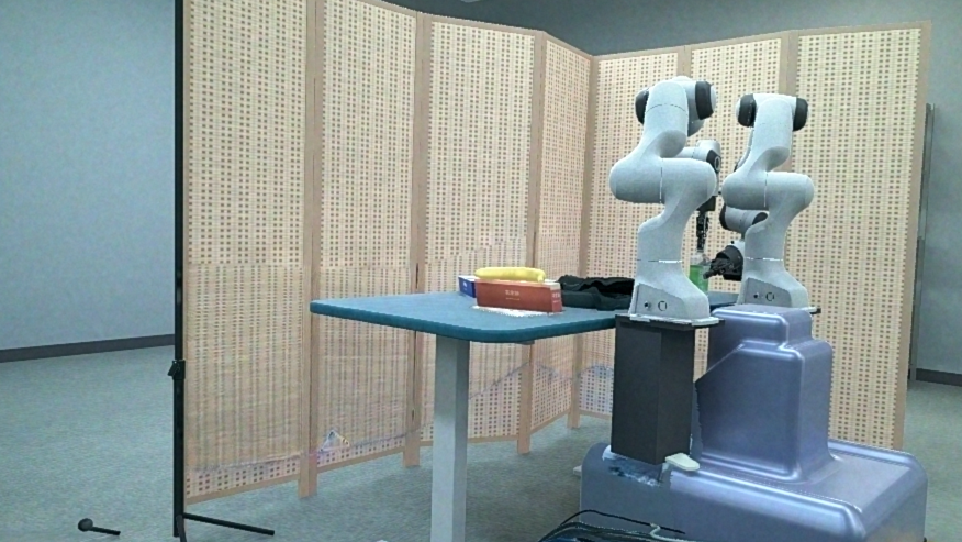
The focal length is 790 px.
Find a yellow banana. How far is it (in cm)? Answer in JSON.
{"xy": [506, 272], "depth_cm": 204.5}
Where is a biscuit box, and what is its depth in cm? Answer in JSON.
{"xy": [549, 294], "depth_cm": 198.3}
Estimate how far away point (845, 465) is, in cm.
200.7
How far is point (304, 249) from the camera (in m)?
2.632
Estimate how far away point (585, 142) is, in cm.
363.0
